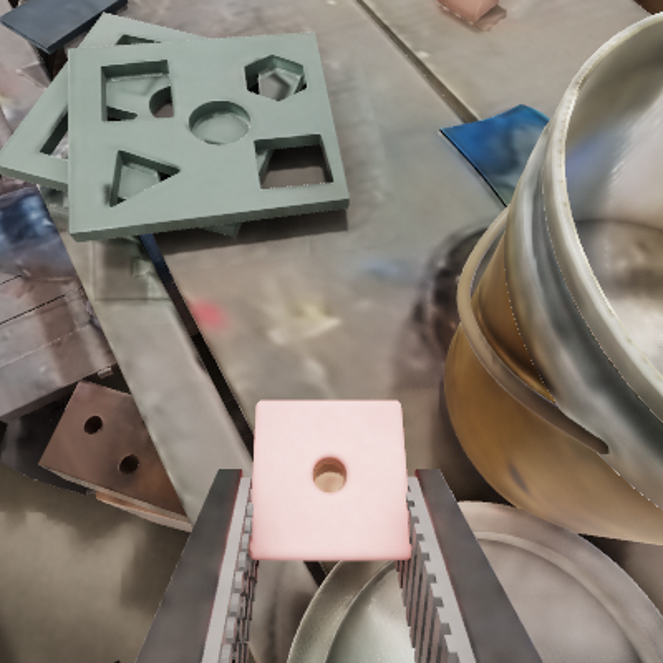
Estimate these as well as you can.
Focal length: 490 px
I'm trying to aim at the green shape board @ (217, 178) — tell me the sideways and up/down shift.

left 4.5cm, up 5.9cm

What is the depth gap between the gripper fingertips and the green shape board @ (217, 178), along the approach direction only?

15.1cm

